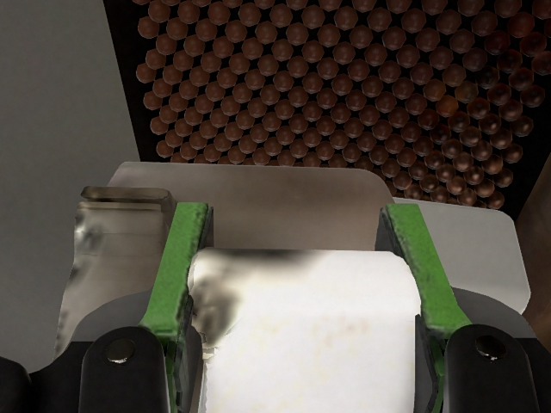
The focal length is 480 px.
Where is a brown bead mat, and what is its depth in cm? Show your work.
Position in the image: (272, 95)
Opposite edges: (144, 104), (538, 104)
Apparent size = 538 - 144 = 394 px
Real size: about 34.7 cm
Distance = focal length * real size / apparent size = 480 * 34.7 / 394 = 42.3 cm
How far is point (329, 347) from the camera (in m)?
0.081
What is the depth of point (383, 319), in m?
0.081
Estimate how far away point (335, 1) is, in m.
0.359
